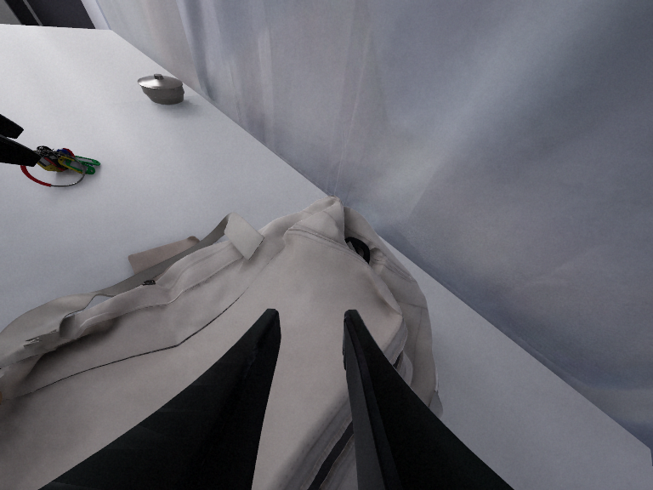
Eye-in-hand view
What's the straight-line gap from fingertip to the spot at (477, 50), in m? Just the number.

0.389

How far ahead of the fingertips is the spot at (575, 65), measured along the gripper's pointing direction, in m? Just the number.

0.194

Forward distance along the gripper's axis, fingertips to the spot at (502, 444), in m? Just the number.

0.086

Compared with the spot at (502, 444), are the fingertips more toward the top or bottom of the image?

top

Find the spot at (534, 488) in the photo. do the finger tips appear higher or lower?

higher

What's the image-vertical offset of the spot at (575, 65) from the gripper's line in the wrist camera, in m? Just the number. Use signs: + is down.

-0.175

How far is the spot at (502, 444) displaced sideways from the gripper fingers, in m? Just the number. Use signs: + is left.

-0.254

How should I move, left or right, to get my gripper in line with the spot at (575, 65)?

right

